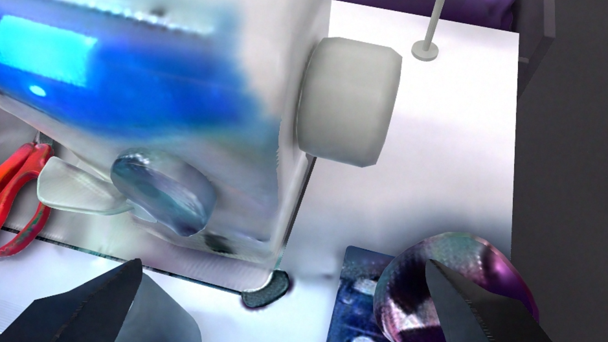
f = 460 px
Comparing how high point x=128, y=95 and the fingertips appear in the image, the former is higher.
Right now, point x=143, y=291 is 15 centimeters from the gripper tips.
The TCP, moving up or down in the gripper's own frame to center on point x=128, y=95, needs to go 4 centimeters up.
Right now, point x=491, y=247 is 28 centimeters from the gripper tips.
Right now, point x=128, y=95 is 14 centimeters from the gripper tips.
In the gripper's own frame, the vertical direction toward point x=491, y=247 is down.
